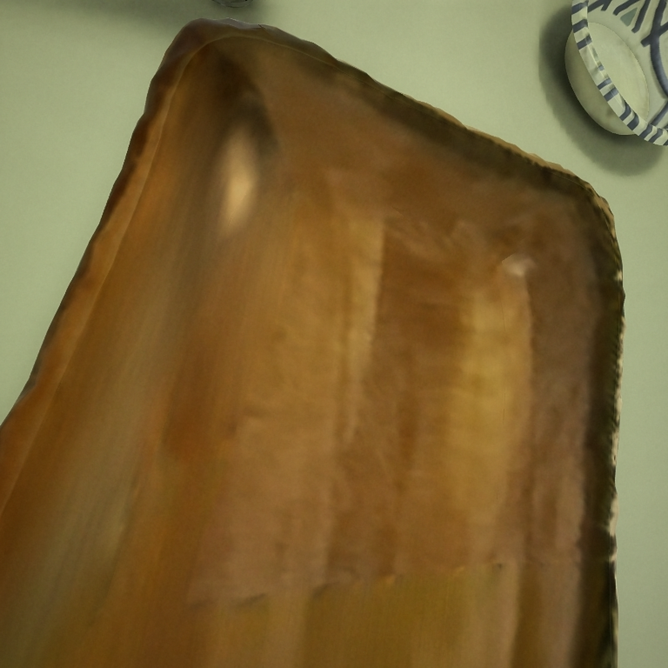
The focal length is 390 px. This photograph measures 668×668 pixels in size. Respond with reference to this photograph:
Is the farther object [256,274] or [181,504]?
[256,274]

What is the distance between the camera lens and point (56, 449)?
4.71 inches

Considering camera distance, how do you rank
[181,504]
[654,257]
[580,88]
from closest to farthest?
[181,504], [580,88], [654,257]

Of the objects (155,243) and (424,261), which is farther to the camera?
(424,261)

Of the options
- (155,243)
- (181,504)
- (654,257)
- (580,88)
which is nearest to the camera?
(155,243)

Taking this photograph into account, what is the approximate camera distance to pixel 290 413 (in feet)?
0.618

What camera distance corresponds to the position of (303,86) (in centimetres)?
16.7

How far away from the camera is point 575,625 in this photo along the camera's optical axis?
187 millimetres

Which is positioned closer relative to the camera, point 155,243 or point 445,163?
point 155,243

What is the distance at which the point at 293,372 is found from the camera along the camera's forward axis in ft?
0.629

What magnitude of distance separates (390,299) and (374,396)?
5.4 cm

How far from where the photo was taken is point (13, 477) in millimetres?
109

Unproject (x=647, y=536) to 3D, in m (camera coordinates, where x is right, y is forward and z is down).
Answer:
(0.225, 0.278, 0.145)

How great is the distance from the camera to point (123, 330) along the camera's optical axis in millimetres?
136

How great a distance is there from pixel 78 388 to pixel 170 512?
72 mm

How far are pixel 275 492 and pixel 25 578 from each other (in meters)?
0.092

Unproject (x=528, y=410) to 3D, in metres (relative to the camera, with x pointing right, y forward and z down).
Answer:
(0.111, 0.221, 0.044)

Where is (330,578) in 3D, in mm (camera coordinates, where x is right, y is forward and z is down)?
(-2, 185, 117)

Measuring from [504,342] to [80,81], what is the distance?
0.261 meters

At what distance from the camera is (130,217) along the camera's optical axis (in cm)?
12.9

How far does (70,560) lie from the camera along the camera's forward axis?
5.24 inches

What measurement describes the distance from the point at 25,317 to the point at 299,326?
0.119m

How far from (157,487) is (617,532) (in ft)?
0.983
